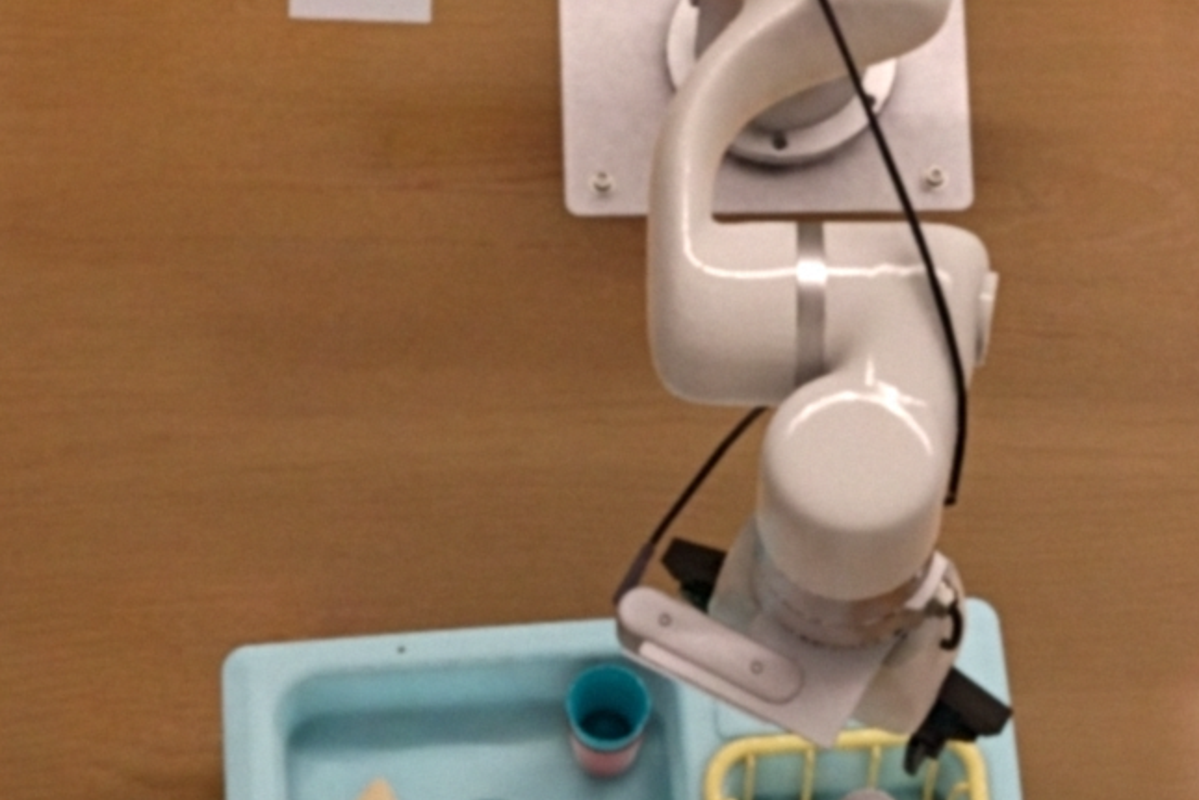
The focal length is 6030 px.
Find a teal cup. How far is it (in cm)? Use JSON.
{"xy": [624, 698], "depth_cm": 308.1}
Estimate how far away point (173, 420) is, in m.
3.196
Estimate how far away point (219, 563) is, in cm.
317.4
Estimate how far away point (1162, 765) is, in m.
3.171
